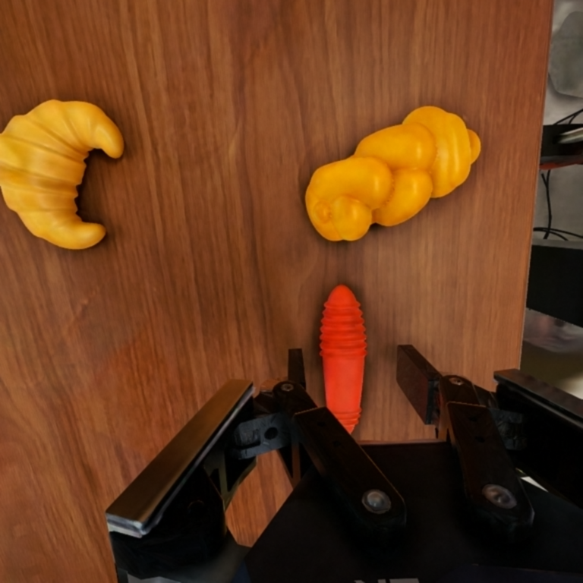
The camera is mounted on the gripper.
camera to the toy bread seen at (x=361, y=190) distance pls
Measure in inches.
5.1 inches.
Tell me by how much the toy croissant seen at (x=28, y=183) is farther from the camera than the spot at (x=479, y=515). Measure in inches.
2.7 inches.
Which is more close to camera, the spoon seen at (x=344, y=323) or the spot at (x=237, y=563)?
The spot at (x=237, y=563).
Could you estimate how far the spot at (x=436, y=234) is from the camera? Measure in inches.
6.3 inches.
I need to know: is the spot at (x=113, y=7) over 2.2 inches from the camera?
Yep.
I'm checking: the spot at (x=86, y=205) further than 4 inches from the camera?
Yep.
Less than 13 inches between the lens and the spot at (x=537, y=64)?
Yep.
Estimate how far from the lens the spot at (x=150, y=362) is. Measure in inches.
6.9 inches.
